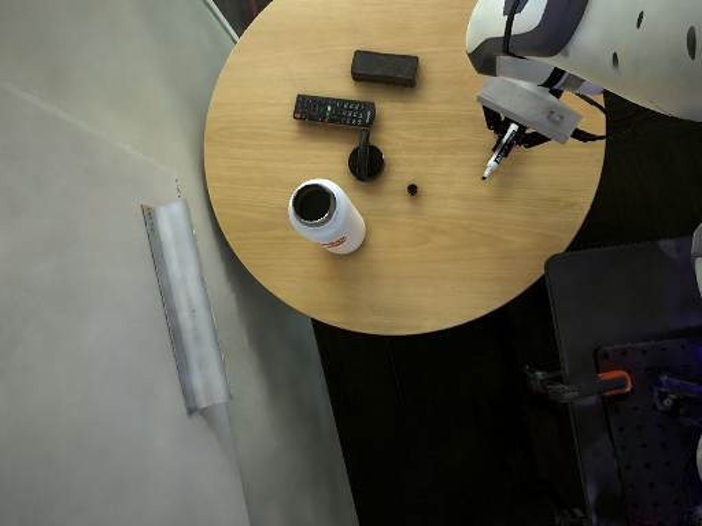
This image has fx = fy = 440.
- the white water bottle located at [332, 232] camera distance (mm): 642
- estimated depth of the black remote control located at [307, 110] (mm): 853
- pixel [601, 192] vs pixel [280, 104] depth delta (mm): 509
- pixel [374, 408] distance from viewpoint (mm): 1452
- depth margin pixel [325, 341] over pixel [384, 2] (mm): 625
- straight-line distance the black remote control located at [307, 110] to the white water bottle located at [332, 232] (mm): 332
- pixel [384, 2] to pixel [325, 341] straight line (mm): 1014
